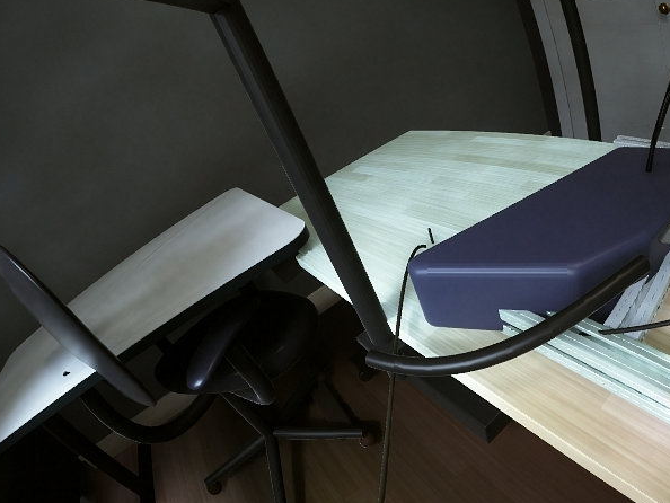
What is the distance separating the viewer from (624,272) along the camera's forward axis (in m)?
0.239

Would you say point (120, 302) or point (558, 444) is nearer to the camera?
point (558, 444)

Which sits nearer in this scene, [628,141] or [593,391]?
[593,391]

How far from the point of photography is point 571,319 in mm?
249

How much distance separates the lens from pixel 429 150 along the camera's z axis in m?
0.936

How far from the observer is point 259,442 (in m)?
1.056

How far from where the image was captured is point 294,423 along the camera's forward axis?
1.217 meters

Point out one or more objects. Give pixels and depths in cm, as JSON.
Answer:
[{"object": "thick black cord", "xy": [463, 364], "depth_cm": 28.9}]

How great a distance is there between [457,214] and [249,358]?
19.87 inches

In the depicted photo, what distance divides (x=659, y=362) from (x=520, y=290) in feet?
0.489

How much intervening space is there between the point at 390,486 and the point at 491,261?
33.60 inches

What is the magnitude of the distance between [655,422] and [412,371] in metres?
0.232

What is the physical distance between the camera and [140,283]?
870mm

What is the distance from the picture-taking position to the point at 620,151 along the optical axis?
15.25 inches

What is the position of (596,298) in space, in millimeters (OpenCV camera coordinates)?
(211, 35, 243)

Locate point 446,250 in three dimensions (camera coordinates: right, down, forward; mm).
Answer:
(116, -1, 372)

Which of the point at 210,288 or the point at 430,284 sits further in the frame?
the point at 210,288

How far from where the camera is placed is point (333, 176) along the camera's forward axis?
1066mm
